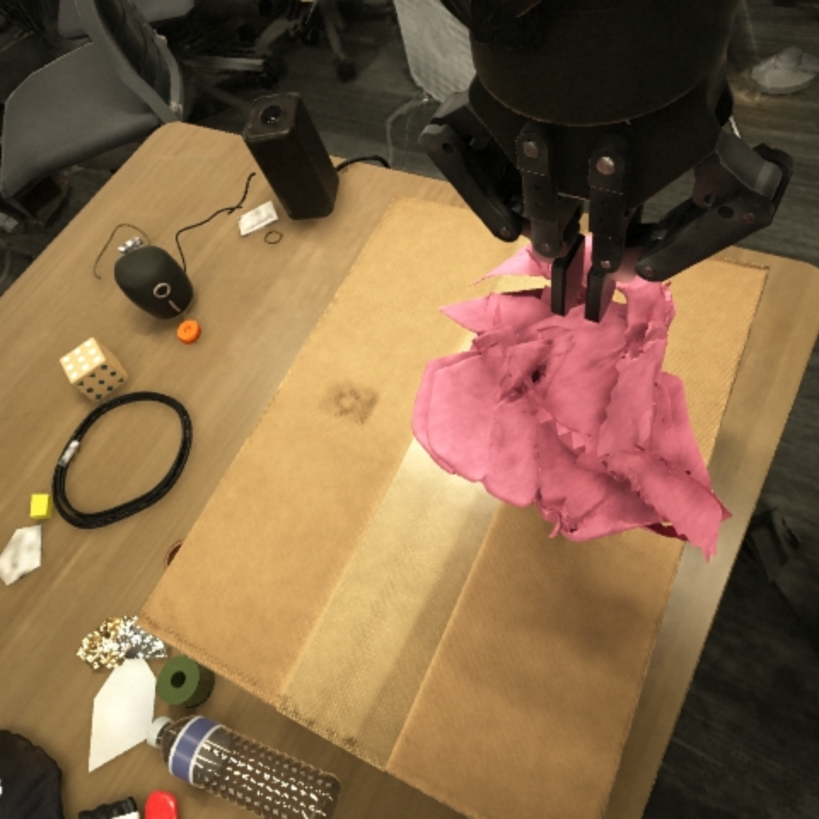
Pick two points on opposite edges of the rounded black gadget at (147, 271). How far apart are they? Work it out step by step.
Physical span ≈ 9.1 cm
Endpoints: (129, 298), (164, 249)
Span in pixels = √((164 - 129)² + (298 - 249)²) = 60 px
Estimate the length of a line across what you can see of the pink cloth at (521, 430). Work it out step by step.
Physical span ≈ 13.2 cm
Endpoints: (428, 455), (683, 388)
Span in pixels = √((683 - 428)² + (455 - 388)²) = 264 px
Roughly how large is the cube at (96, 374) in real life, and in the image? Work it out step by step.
Physical span ≈ 7.8 cm
Endpoints: (77, 348), (109, 393)
Span in pixels = √((109 - 77)² + (393 - 348)²) = 55 px
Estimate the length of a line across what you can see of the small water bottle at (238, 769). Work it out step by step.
Physical span ≈ 19.8 cm
Endpoints: (158, 734), (334, 812)
Span in pixels = √((334 - 158)² + (812 - 734)²) = 193 px
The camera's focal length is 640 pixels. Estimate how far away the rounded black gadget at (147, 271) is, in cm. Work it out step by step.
Depth = focal length × physical span / span in pixels = 640 × 9.1 / 60 = 97.1 cm
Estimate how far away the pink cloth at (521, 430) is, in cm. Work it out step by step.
Depth = focal length × physical span / span in pixels = 640 × 13.2 / 264 = 32.0 cm
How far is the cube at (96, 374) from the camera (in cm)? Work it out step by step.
Depth = focal length × physical span / span in pixels = 640 × 7.8 / 55 = 90.8 cm
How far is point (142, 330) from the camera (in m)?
1.018
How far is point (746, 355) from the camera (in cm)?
76.5
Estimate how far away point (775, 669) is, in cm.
122.5
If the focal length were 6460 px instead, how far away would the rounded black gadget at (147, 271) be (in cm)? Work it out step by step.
Depth = focal length × physical span / span in pixels = 6460 × 9.1 / 60 = 979.8 cm
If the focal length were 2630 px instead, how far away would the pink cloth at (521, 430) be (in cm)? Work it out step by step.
Depth = focal length × physical span / span in pixels = 2630 × 13.2 / 264 = 131.5 cm
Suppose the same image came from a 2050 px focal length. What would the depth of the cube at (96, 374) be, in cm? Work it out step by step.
Depth = focal length × physical span / span in pixels = 2050 × 7.8 / 55 = 290.7 cm
